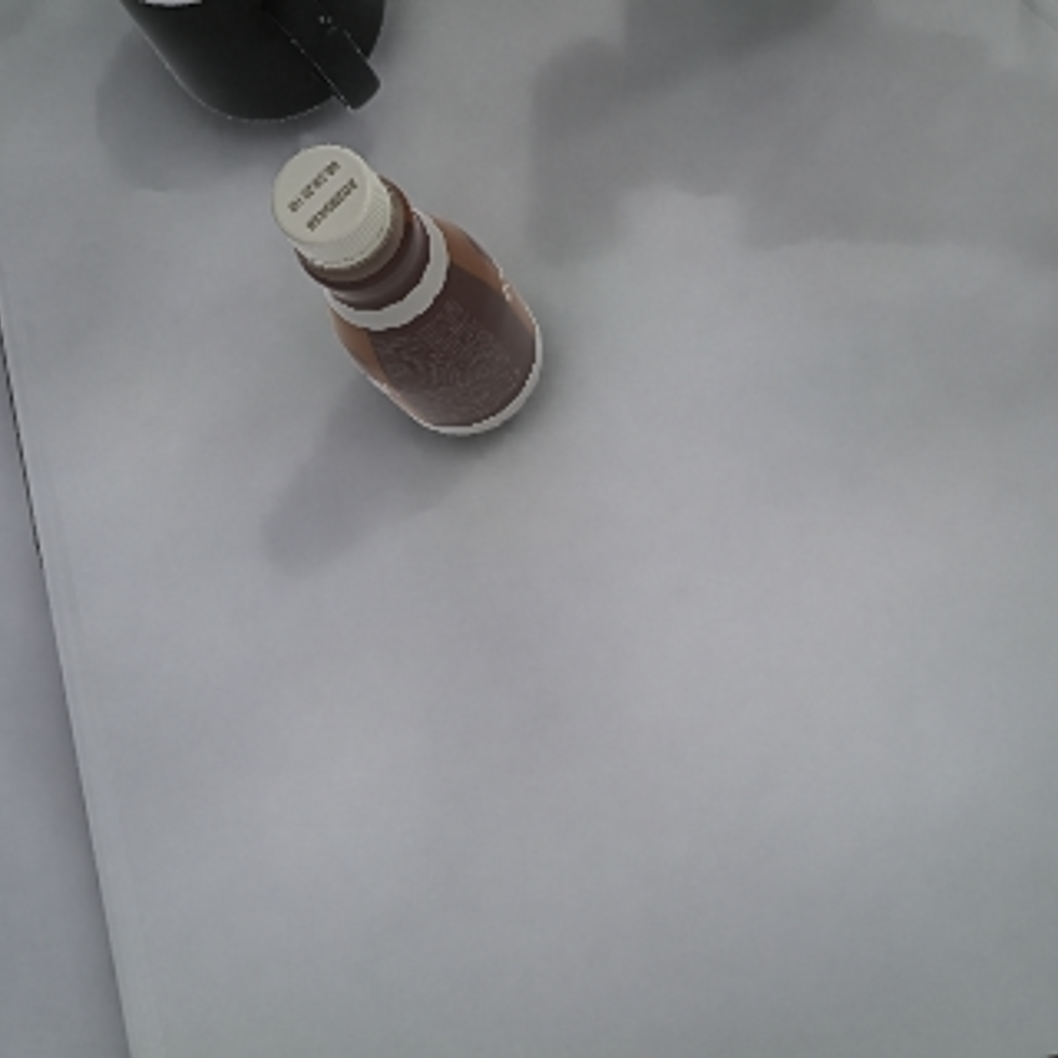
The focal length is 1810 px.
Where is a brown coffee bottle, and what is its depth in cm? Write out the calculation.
Location: (401, 312)
Endpoints: (364, 373), (485, 251)
Size in the image = √((485 - 364)² + (373 - 251)²) = 172 px
Physical size ≈ 5.7 cm
Distance from the camera = focal length · physical size / size in the image = 1810 · 5.7 / 172 = 60.0 cm
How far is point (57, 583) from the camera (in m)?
0.700
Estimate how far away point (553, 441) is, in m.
0.663
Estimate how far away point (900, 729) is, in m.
0.611
